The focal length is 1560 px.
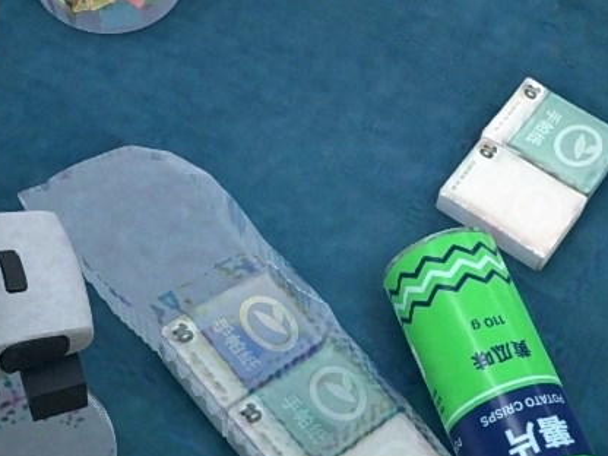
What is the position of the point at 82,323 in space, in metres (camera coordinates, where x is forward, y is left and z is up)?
(0.662, 0.094, -0.041)

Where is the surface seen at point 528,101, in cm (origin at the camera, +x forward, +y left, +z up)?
(95.4, -13.7, 7.7)

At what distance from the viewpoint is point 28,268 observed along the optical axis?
2.186ft

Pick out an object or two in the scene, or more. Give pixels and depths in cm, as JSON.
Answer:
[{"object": "green chips can", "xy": [474, 304], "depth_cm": 82.3}, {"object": "clear plastic pack", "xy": [272, 392], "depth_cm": 81.5}]

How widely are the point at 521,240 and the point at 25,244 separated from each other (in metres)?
0.336

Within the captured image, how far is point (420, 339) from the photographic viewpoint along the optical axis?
834 millimetres

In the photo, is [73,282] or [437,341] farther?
[437,341]

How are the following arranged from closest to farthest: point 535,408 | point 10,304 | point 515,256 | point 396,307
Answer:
point 10,304
point 535,408
point 396,307
point 515,256

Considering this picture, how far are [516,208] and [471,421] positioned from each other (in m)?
0.162

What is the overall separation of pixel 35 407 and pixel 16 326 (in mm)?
46

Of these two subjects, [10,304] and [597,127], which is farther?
[597,127]

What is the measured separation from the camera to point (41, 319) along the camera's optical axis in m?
0.655

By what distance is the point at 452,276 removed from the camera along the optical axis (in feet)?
2.727

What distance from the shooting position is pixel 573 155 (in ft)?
3.071

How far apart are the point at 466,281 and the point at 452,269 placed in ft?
0.034

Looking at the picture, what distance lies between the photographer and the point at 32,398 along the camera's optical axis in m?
0.668

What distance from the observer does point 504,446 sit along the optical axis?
0.787 m

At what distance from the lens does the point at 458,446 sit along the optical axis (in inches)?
31.97
